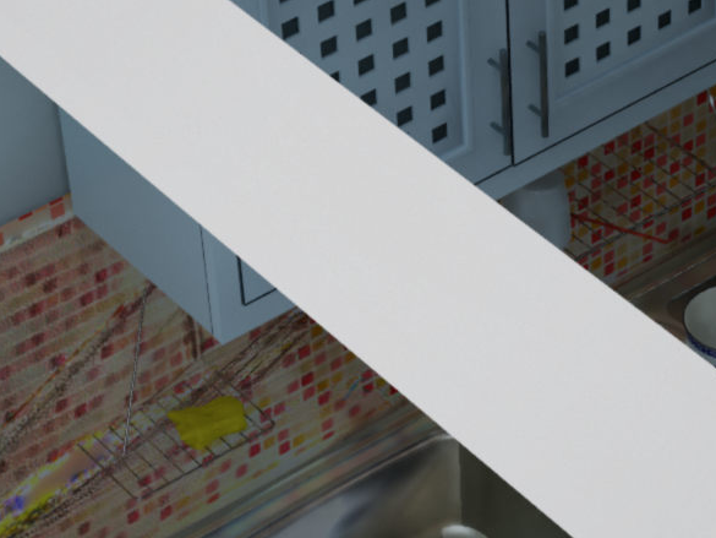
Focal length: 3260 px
Seen from the camera, the yellow sponge at [224, 420] lies at a depth of 4.25 m.
Behind the spot at [601, 9], at a greater camera distance, sits the spot at [397, 494], by 0.62 m.
The spot at [132, 496] lies at roughly 4.18 m from the camera.
The distance between the lens and the spot at [162, 507] is 4.44 m.
In camera coordinates, the spot at [64, 515] has a depth of 4.33 m.
The image puts the spot at [152, 476] at a depth of 4.39 m.
In camera coordinates, the spot at [317, 374] has a depth of 4.50 m.
